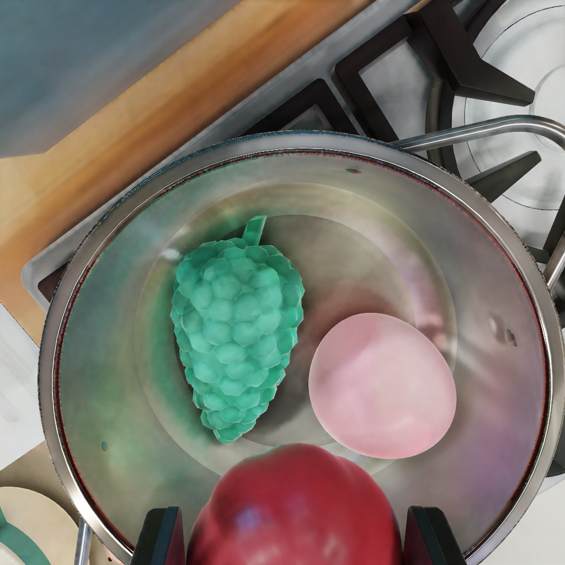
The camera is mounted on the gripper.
Operator: depth from camera for the green toy grapes at 217,325
Robot: 5.0 inches
Operator: Depth estimate for the pink toy fruit at 356,367, please.
Robot: 5.1 inches
Operator: The surface at 155,427 or the surface at 441,240, which one's closer?
Robot: the surface at 441,240
Operator: Camera-to-surface at 419,48 range?
Robot: 6.4 inches
Operator: Taking depth into account, what's the distance between the green toy grapes at 217,325 and the surface at 419,48?
Robot: 4.9 inches
Operator: closer to camera: the surface at 481,452 or the surface at 561,433?
Robot: the surface at 481,452
Operator: Find the depth of the surface at 459,22.
Robot: 5.9 inches
Operator: The surface at 207,227 — depth?
Robot: 6.2 inches
